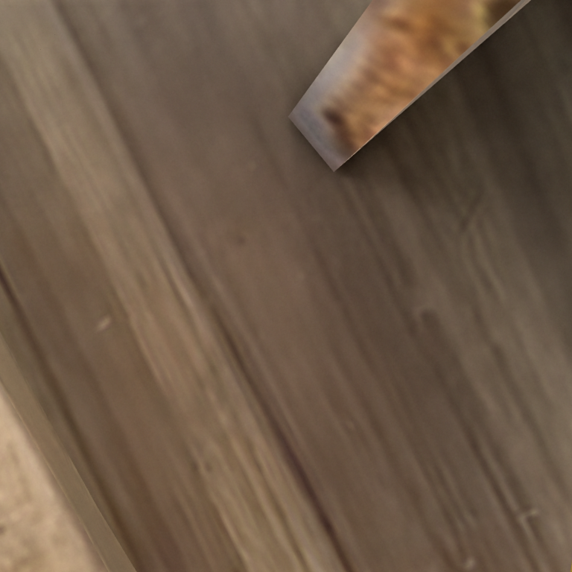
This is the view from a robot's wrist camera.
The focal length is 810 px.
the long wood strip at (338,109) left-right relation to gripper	right
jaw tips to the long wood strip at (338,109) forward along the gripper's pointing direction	12.8 cm
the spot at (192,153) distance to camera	22.3 cm
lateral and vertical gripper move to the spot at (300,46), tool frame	right: 1.4 cm; up: 3.6 cm
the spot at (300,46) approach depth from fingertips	15.8 cm
